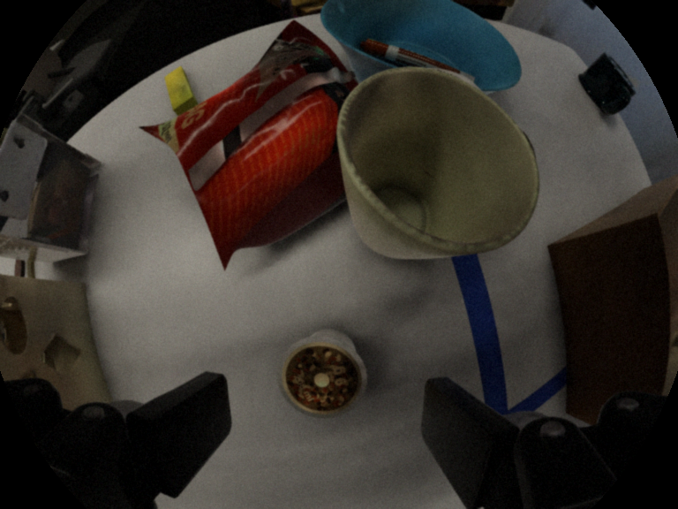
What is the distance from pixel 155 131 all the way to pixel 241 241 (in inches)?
3.59

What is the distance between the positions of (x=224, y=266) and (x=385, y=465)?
198 millimetres

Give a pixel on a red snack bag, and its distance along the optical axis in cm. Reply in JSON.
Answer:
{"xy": [245, 163], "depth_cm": 11.0}

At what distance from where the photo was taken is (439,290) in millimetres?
168

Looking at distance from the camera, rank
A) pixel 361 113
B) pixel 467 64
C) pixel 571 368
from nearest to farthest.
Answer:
pixel 361 113 < pixel 571 368 < pixel 467 64

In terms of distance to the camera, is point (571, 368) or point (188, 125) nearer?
point (188, 125)

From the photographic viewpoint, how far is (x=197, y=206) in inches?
6.93

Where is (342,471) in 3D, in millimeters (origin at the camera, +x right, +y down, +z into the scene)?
(3, 177, 147)

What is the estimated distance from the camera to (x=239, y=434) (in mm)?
150

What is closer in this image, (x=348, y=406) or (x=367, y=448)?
(x=348, y=406)

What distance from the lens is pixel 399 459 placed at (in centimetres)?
14.8

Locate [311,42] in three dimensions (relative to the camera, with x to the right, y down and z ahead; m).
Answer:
(-0.019, -0.147, 0.127)

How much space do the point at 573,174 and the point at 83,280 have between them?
0.57 meters

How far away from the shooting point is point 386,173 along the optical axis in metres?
0.16

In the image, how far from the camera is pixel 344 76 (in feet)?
0.45

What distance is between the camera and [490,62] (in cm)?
15.7

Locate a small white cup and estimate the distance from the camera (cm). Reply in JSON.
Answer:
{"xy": [307, 368], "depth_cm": 11.5}

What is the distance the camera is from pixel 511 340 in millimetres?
162

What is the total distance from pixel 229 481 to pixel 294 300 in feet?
0.62
